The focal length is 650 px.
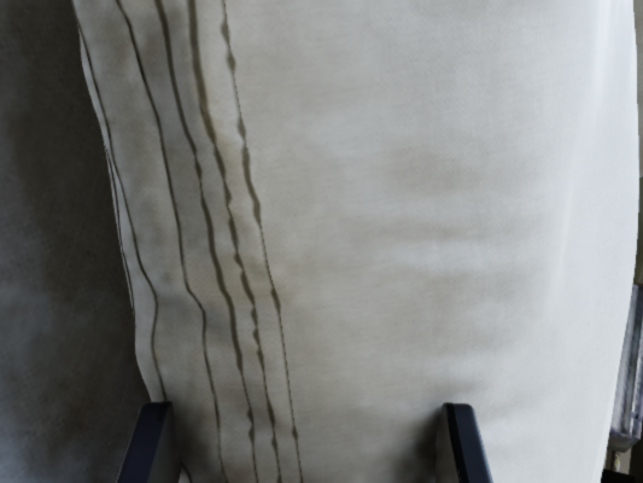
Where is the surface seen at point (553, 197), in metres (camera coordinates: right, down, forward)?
(0.049, -0.009, 0.138)

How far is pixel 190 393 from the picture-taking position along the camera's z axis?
13.5 centimetres

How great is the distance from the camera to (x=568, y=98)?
0.447ft

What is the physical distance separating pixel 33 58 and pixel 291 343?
0.09 metres

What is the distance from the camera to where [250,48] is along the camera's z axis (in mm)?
101

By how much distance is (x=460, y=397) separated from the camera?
0.465 feet

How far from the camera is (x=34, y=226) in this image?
0.514 ft

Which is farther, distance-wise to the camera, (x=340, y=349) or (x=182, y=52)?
(x=340, y=349)

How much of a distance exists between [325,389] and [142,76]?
6.9 centimetres

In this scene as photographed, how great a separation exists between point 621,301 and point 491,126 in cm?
12.7

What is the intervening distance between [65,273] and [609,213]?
164mm

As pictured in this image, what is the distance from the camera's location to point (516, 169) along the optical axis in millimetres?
128

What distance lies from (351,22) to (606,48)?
0.11 metres

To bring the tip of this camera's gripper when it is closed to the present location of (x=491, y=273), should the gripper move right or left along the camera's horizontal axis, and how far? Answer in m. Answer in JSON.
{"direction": "right", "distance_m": 0.038}

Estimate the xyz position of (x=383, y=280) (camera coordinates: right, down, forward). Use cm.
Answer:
(1.2, 0.8, 12.5)

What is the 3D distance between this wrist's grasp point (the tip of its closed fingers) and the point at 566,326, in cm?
7.7

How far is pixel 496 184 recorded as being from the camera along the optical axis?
5.00 inches

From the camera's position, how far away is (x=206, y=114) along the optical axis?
0.10 meters

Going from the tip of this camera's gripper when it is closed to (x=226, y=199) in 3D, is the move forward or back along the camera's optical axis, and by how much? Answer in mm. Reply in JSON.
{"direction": "back", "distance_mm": 36}

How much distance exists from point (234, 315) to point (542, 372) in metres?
0.09

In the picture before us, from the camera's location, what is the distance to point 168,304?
5.21 inches

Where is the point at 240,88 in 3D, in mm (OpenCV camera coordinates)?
(-13, -24, 103)

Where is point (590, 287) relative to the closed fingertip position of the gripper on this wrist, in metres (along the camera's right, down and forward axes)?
(0.083, -0.027, 0.044)

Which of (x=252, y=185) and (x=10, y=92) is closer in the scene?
(x=252, y=185)

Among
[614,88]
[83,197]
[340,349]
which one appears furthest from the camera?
[614,88]

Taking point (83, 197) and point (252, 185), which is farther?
point (83, 197)

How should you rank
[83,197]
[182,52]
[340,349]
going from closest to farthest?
1. [182,52]
2. [340,349]
3. [83,197]
